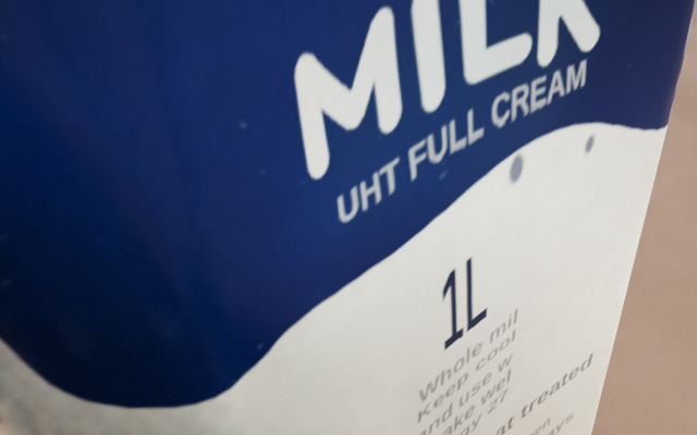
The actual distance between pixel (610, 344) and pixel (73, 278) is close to 10 cm.
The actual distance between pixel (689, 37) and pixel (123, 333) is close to 35 cm.
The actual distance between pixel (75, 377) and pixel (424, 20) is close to 4 cm.
